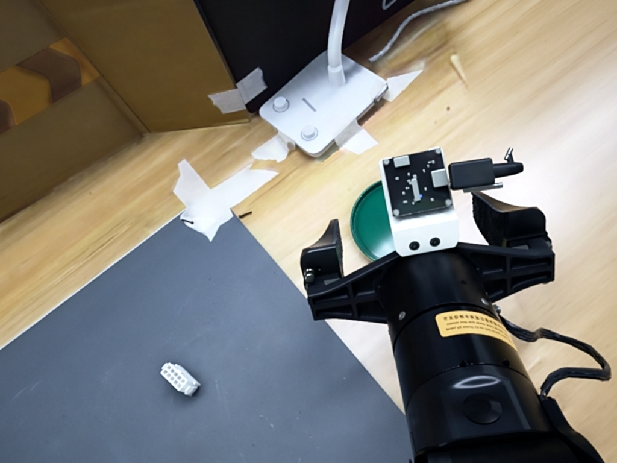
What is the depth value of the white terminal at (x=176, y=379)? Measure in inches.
15.0
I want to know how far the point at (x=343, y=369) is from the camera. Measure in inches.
15.1
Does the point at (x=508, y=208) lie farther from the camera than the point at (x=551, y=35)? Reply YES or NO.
NO
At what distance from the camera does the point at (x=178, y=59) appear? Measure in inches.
16.8
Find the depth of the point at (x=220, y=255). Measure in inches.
17.6
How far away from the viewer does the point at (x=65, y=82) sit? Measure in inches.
17.0
